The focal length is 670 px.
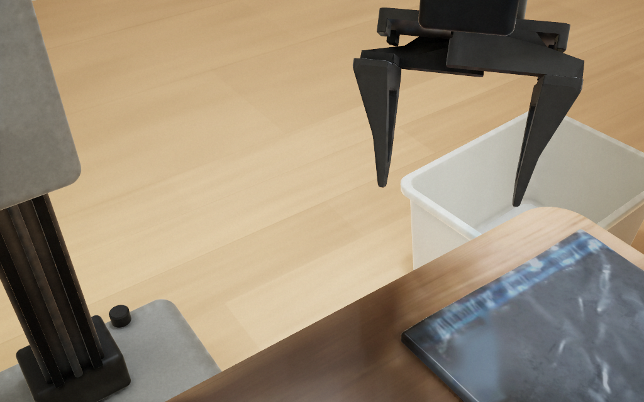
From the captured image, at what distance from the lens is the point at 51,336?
1093 millimetres

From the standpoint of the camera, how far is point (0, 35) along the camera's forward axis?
2.248 ft

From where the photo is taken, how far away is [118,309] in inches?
53.16

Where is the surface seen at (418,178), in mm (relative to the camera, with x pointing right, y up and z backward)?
(231, 53, -1603)

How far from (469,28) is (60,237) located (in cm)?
85.7

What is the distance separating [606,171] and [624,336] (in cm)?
122.0

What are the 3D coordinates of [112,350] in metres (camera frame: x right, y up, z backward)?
(-0.374, -0.267, -1.201)

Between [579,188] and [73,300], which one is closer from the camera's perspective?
[73,300]

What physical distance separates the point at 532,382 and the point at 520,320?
0.071m

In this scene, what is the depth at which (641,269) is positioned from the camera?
0.687 metres

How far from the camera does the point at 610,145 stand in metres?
1.696

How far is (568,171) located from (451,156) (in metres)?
0.396

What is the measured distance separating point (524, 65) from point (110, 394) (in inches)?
42.78

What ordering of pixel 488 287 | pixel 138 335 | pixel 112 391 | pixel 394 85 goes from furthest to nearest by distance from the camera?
pixel 138 335
pixel 112 391
pixel 488 287
pixel 394 85

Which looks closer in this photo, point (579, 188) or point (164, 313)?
point (164, 313)

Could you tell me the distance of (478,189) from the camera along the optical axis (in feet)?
5.890

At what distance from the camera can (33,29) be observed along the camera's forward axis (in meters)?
0.705

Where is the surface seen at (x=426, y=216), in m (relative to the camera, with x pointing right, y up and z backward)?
(0.244, -0.036, -1.560)

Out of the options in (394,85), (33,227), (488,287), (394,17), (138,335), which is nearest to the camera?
(394,17)

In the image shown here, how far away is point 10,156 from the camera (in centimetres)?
75.7

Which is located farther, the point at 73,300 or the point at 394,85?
the point at 73,300

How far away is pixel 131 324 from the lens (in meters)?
1.358

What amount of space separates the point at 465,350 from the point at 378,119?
1.003ft
